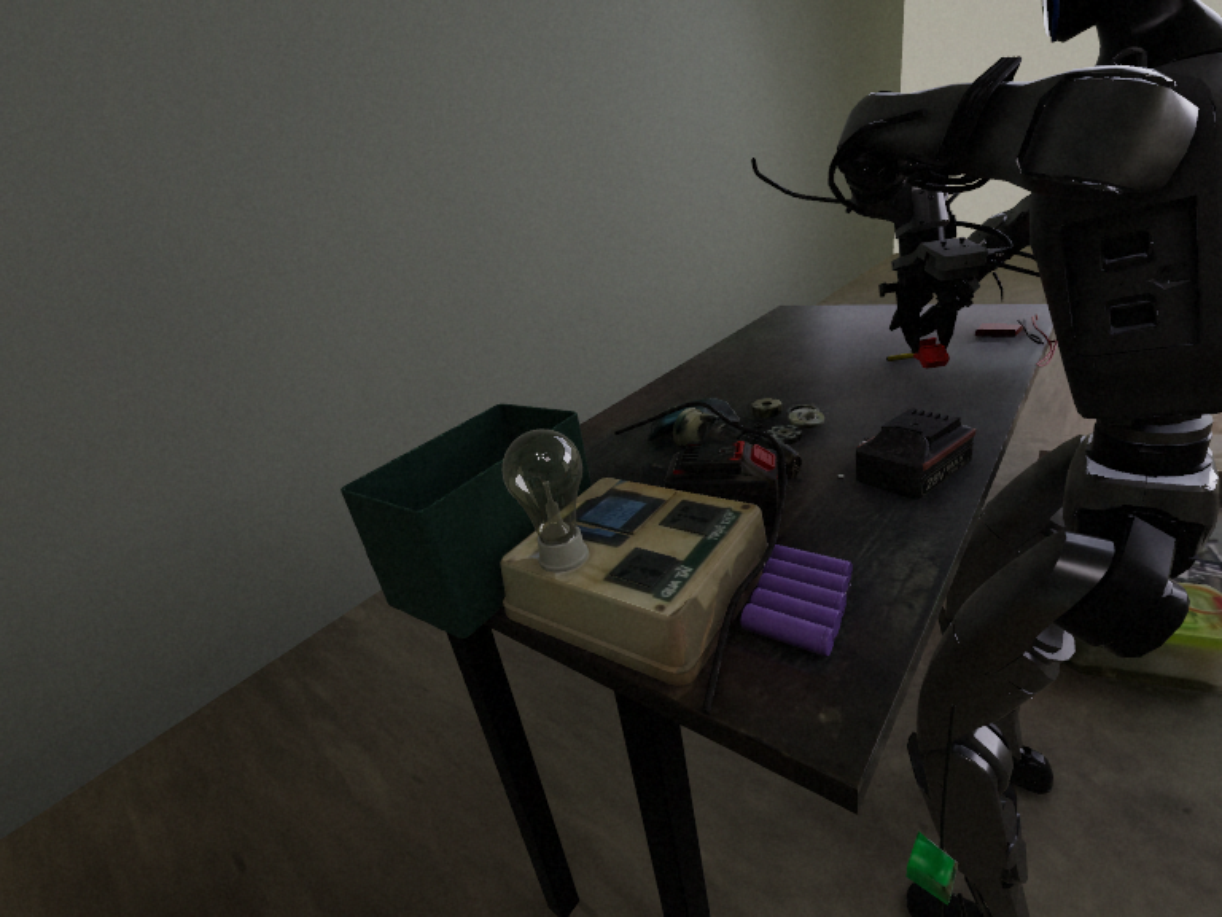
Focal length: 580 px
Question: Planning a pinch grasp on the clear light bulb located at (543,454): how wide is it? Answer in mm.
Answer: 51 mm

Question: Report the point-to-point distance between the clear light bulb located at (543,454) and the cream test box located at (638,573). Answer in mm.
Answer: 114 mm

Question: Figure out the length of the clear light bulb located at (543,454). Answer in mm.
Answer: 85 mm

